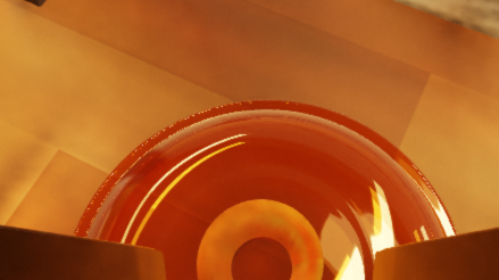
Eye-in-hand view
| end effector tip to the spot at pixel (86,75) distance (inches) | 3.0 |
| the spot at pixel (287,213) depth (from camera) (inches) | 4.0 |
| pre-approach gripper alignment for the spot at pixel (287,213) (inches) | right 0.1 / up 0.3 |
